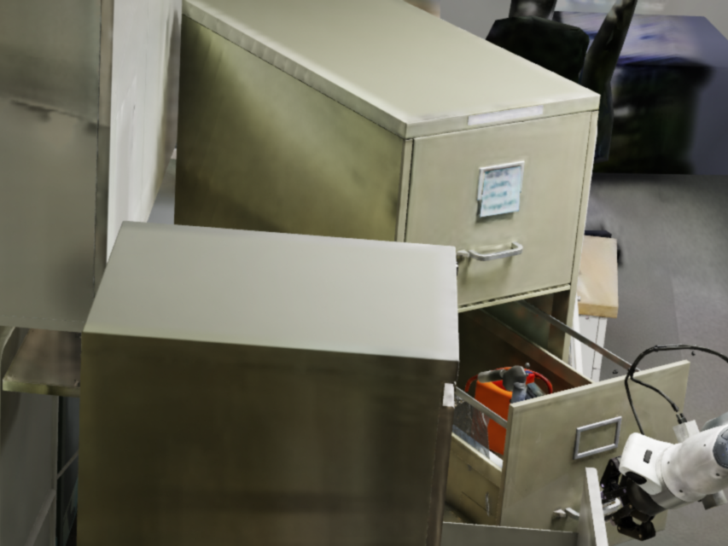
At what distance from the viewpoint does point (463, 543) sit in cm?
310.6

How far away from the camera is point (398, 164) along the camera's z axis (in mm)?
3171

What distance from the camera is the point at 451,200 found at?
324.0 cm

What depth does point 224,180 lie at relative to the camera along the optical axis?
3.646 metres

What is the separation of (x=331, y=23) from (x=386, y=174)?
489 mm

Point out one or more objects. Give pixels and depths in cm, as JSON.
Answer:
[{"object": "paper note", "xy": [495, 192], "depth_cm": 328.0}]

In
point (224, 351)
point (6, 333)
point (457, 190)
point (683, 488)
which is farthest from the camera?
point (6, 333)

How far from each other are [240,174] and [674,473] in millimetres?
1009

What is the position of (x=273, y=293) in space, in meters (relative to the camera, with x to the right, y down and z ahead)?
(-0.119, 0.028, 2.736)

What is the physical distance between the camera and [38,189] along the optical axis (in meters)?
3.019

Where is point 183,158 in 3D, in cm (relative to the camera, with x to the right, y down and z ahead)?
(-32.7, -20.8, 376.0)

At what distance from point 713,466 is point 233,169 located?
1.097m

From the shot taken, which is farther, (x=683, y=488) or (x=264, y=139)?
(x=264, y=139)

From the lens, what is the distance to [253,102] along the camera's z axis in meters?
3.512

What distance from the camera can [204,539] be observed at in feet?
8.854

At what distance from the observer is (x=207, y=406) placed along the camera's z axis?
2623 mm

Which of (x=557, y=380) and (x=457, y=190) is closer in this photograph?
(x=457, y=190)

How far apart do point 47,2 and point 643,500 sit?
112.9 cm
